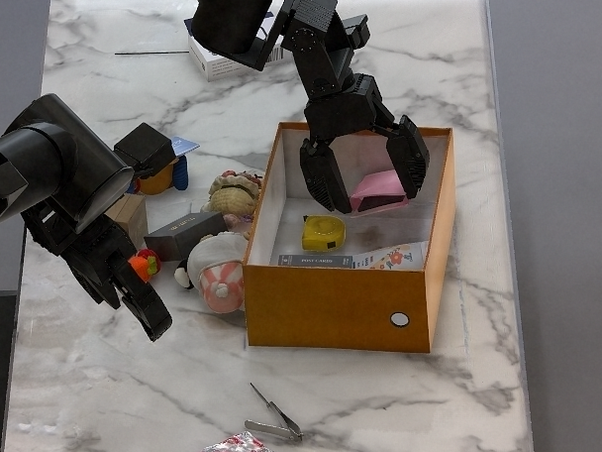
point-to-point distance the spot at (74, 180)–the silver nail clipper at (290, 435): 0.51 m
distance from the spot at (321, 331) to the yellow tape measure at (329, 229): 0.20 m
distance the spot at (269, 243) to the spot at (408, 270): 0.26 m
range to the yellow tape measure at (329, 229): 3.92 m
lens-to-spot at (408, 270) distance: 3.69 m
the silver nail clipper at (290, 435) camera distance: 3.64 m
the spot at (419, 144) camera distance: 3.83 m
